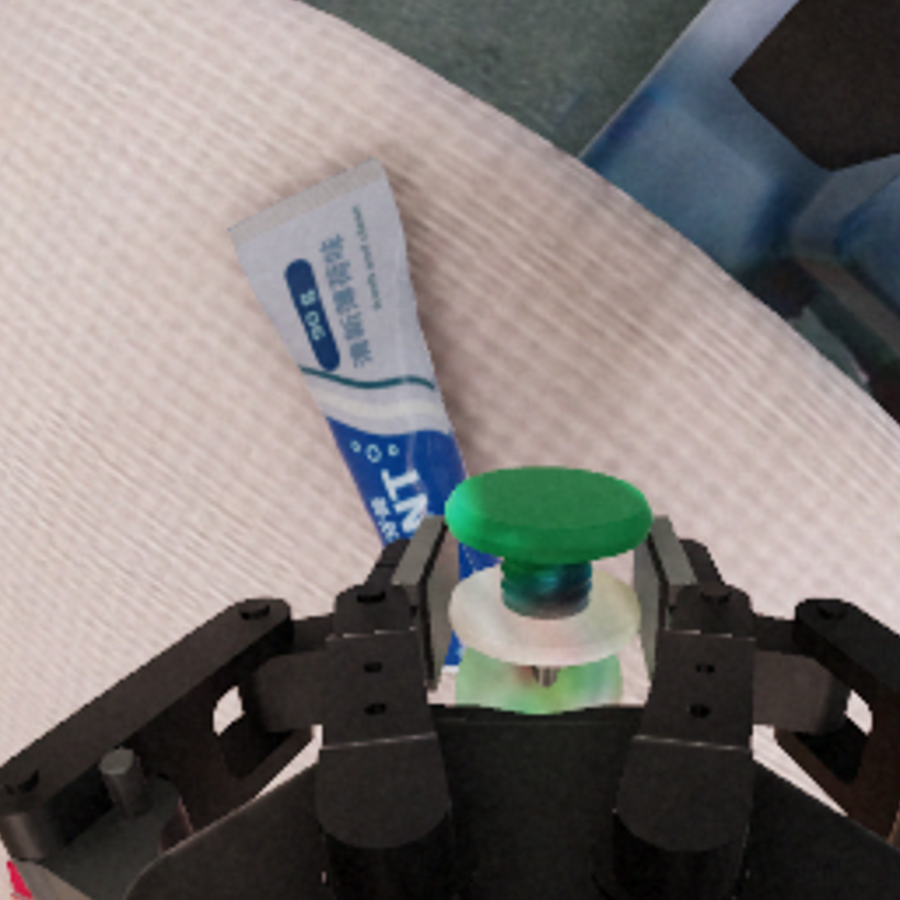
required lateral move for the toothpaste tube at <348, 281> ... left
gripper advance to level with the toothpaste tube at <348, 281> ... 7.8 cm
